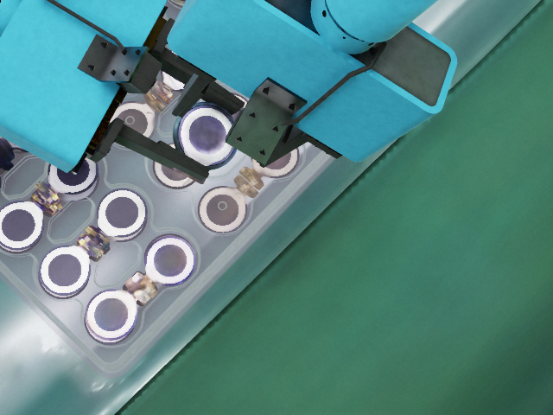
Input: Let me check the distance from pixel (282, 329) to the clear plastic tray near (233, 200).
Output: ~12.2 cm
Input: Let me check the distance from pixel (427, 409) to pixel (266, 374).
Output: ~14.2 cm
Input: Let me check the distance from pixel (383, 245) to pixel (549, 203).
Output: ~15.9 cm
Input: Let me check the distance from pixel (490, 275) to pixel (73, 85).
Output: ~42.8 cm
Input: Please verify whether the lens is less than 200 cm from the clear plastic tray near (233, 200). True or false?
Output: true
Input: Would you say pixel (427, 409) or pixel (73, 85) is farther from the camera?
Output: pixel (427, 409)
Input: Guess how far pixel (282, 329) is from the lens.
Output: ~89.3 cm
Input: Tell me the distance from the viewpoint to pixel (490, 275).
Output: ~91.3 cm
